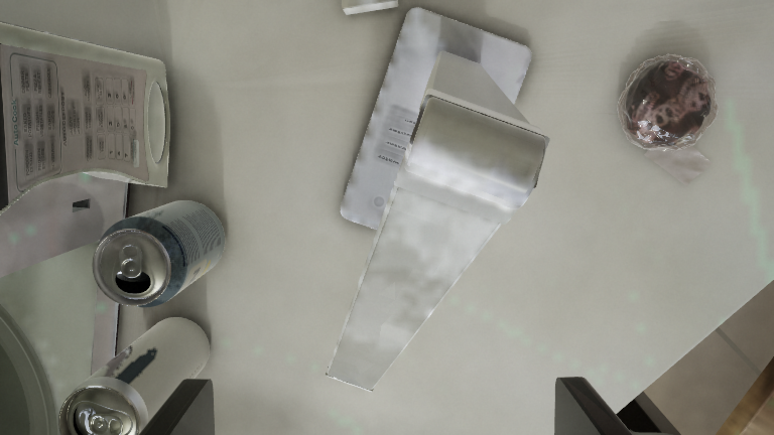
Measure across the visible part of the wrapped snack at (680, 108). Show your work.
True size ≈ 7.3 cm
Edge pixels: (642, 147), (712, 77)
Apparent size = √((712 − 642)² + (147 − 77)²) = 99 px
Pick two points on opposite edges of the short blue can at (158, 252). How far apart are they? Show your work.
True size ≈ 6.5 cm
Edge pixels: (144, 211), (173, 296)
Apparent size = √((173 − 144)² + (296 − 211)²) = 90 px
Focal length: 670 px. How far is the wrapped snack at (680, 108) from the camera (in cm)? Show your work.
Depth = focal length × true size / apparent size = 670 × 7.3 / 99 = 49.4 cm
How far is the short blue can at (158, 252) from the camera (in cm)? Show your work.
Depth = focal length × true size / apparent size = 670 × 6.5 / 90 = 48.4 cm
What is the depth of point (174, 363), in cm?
50.8
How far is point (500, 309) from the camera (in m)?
0.574
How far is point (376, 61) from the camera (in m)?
0.547
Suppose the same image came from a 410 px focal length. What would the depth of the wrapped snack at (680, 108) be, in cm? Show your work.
Depth = focal length × true size / apparent size = 410 × 7.3 / 99 = 30.2 cm
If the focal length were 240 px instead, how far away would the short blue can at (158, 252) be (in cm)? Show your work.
Depth = focal length × true size / apparent size = 240 × 6.5 / 90 = 17.3 cm
